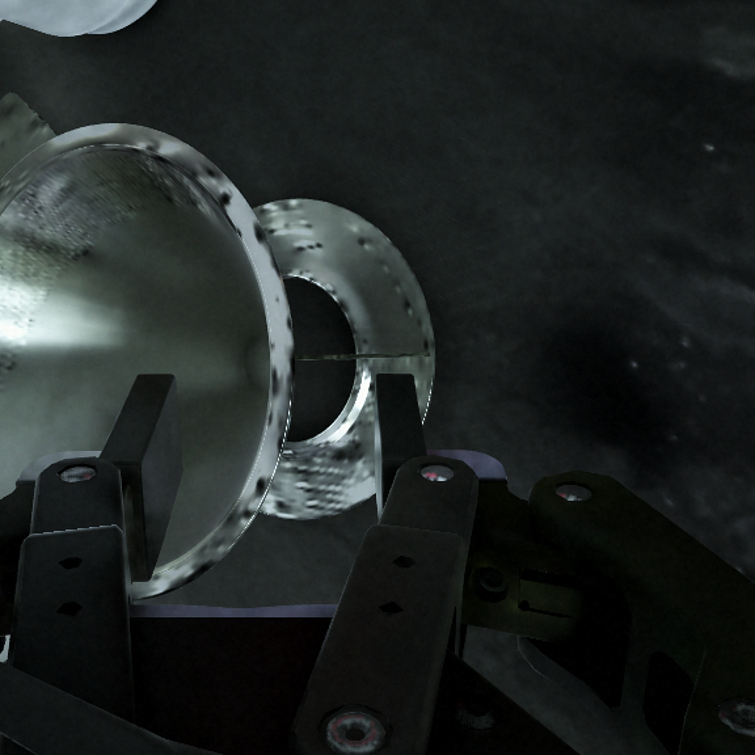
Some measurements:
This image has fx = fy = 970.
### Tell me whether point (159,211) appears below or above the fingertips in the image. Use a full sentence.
Point (159,211) appears above the fingertips in the image.

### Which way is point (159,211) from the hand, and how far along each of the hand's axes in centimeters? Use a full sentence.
Relative to the gripper's fingertips, point (159,211) is positioned 3.3cm left, 2.5cm up and 7.1cm forward.

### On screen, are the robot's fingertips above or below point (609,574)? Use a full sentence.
In the image, the robot's fingertips are above point (609,574).

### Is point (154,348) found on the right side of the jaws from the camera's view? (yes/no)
no

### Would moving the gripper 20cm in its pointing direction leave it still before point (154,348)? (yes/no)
no

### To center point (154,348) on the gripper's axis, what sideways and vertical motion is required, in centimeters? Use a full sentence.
Aligning the claw with point (154,348) in the gripper frame takes 4.1cm left and 1.9cm down.

